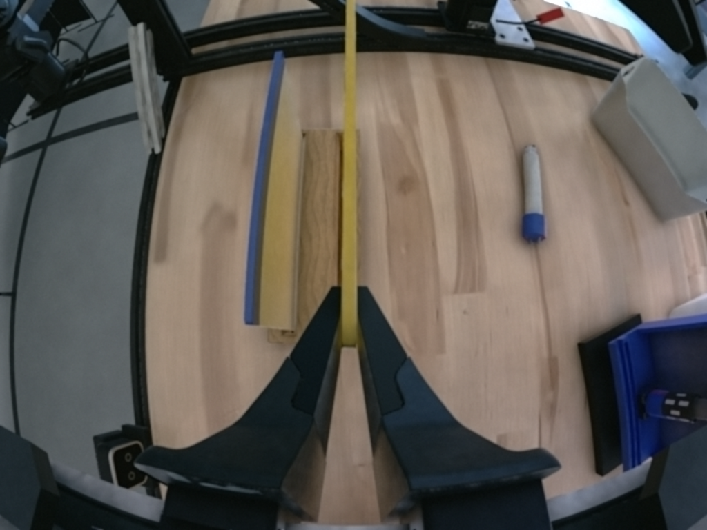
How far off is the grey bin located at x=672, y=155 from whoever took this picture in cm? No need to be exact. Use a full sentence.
Looking through the camera, the grey bin located at x=672, y=155 is about 30 centimetres away.
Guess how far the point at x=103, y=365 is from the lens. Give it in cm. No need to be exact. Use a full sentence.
Along the camera's viewing axis, the point at x=103, y=365 is 108 centimetres out.
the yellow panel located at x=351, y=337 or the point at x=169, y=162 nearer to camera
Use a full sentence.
Comparing how far the yellow panel located at x=351, y=337 and the point at x=169, y=162 are from the camera, the nearer is the yellow panel located at x=351, y=337.
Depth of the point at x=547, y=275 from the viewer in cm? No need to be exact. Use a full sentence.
The point at x=547, y=275 lies at roughly 28 centimetres from the camera.
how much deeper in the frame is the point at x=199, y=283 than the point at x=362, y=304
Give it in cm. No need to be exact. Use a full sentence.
The range offset of the point at x=199, y=283 beyond the point at x=362, y=304 is 18 centimetres.
